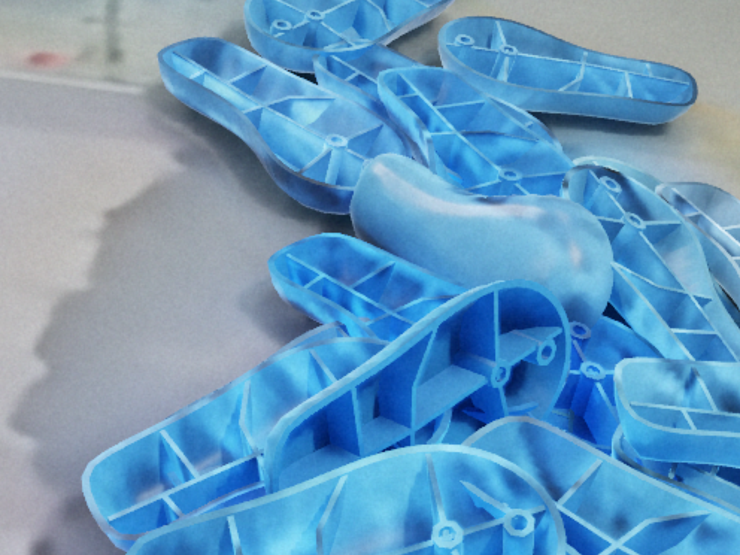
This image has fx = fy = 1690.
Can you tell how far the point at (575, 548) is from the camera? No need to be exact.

It's 30 cm away.

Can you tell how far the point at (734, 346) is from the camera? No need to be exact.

It's 37 cm away.

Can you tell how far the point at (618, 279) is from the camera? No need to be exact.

It's 36 cm away.

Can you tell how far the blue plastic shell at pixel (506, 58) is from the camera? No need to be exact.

It's 46 cm away.

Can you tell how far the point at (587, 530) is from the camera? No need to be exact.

It's 29 cm away.

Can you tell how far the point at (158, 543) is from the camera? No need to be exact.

It's 28 cm away.

